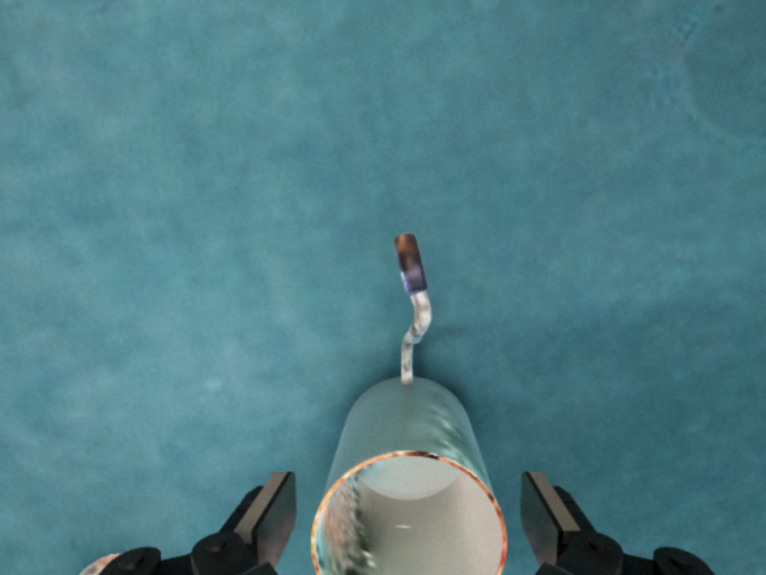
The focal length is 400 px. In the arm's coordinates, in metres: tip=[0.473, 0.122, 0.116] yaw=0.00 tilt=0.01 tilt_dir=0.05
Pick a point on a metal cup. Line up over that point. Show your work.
Metal cup: at (396, 461)
Spot straight below the gripper: (408, 433)
Gap right in the image: about -0.006 m
Gap up in the image: about -0.015 m
Image right, in the arm's axes = (cos(yaw), sin(yaw)) = (cos(0.00), sin(0.00)) = (1.000, 0.000)
Image up, in the arm's axes = (-sin(yaw), cos(yaw)) = (0.000, 1.000)
Move = gap right * image right + gap up * image up = -0.006 * (1.000, 0.000) + (-0.015) * (0.000, 1.000) = (-0.006, -0.015) m
Target = tip + move = (0.473, 0.122) + (-0.006, -0.015) = (0.467, 0.107) m
Distance to move = sqrt((-0.006)^2 + (-0.015)^2) = 0.016 m
Lined up before moving (within 0.02 m)? 0.016 < 0.02, so yes
